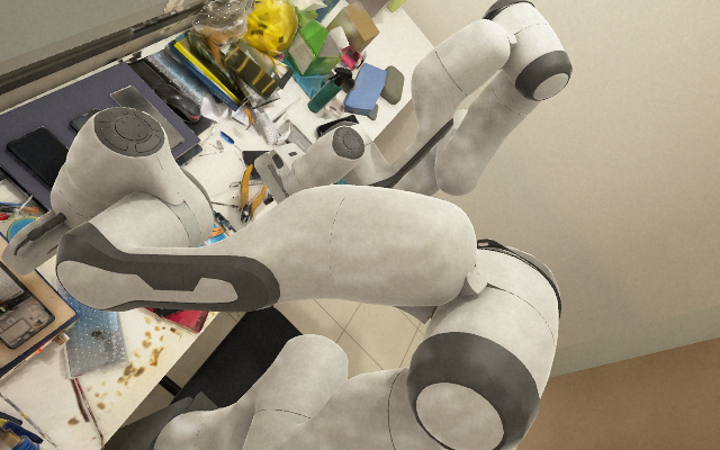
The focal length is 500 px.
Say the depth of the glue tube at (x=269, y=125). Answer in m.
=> 1.30
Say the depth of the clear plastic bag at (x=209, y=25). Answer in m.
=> 1.21
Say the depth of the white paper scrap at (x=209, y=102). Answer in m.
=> 1.21
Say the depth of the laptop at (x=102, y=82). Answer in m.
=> 1.05
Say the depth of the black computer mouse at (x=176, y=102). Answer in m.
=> 1.14
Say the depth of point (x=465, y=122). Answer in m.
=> 1.13
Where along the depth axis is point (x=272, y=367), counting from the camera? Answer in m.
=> 0.68
